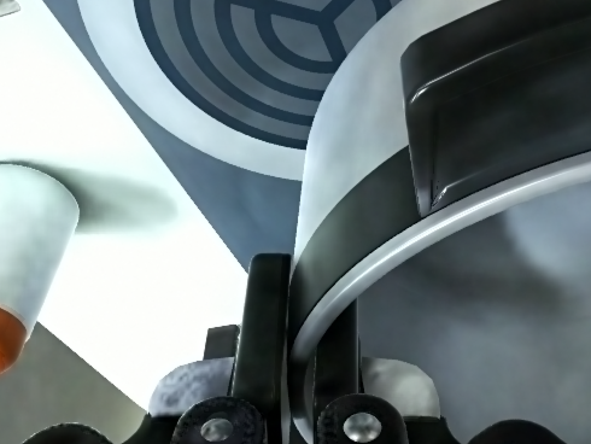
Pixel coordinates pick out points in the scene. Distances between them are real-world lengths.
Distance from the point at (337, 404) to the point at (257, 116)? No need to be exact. 12cm
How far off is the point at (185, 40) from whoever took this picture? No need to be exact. 19cm
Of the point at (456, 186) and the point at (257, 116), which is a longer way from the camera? the point at (257, 116)
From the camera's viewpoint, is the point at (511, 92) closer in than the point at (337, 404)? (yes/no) yes
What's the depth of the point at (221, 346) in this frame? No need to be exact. 29cm
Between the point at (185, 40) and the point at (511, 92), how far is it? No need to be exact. 12cm
